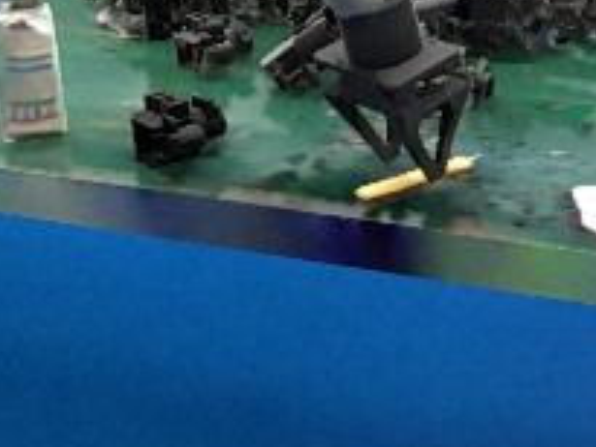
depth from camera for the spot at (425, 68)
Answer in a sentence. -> In this image, the depth of the spot at (425, 68) is roughly 112 cm.
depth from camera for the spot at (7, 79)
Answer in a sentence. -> In this image, the depth of the spot at (7, 79) is roughly 131 cm.
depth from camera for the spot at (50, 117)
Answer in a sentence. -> In this image, the depth of the spot at (50, 117) is roughly 133 cm.
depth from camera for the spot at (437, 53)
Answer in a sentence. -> In this image, the depth of the spot at (437, 53) is roughly 113 cm.
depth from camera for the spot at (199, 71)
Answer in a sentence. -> In this image, the depth of the spot at (199, 71) is roughly 147 cm.
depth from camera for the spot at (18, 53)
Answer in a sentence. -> In this image, the depth of the spot at (18, 53) is roughly 130 cm.
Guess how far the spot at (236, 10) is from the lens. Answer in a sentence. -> Relative to the camera, the spot at (236, 10) sits at a depth of 161 cm.
